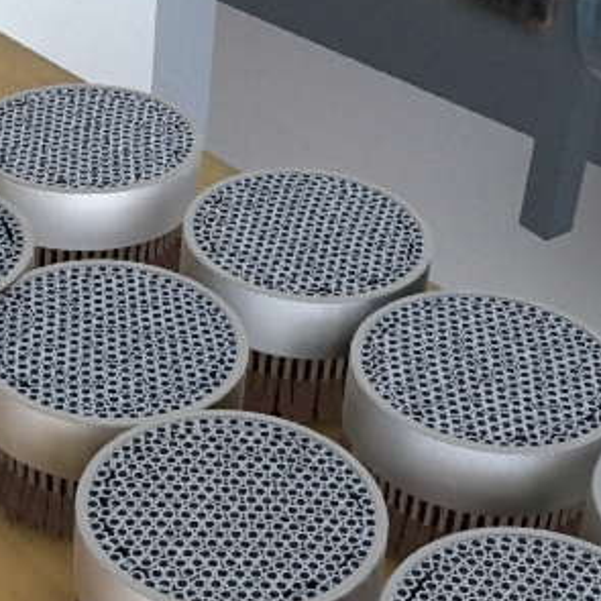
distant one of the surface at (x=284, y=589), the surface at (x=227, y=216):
the surface at (x=227, y=216)
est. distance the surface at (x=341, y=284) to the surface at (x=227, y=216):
2.2 inches
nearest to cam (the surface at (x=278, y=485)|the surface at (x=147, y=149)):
the surface at (x=278, y=485)
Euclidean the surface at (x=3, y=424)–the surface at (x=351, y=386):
4.5 inches
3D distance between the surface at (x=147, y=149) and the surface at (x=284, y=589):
9.6 inches
